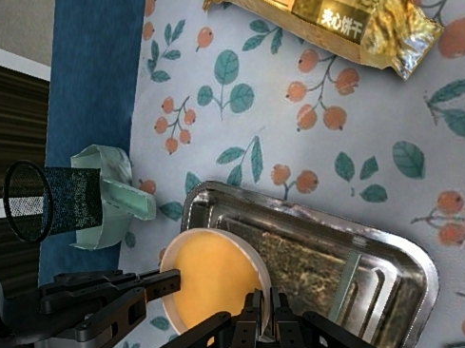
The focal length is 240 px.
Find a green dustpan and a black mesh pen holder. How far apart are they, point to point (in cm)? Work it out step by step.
Green dustpan: at (112, 228), depth: about 32.2 cm
Black mesh pen holder: at (50, 219), depth: about 25.3 cm
Gap across the image: about 2.7 cm
Depth gap = 32.2 - 25.3 = 6.9 cm
Total distance = sqrt(gap across the image^2 + depth gap^2) = sqrt(2.7^2 + 6.9^2) = 7.4 cm
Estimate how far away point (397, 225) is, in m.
0.217
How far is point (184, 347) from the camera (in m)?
0.131
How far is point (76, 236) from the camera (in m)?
0.395
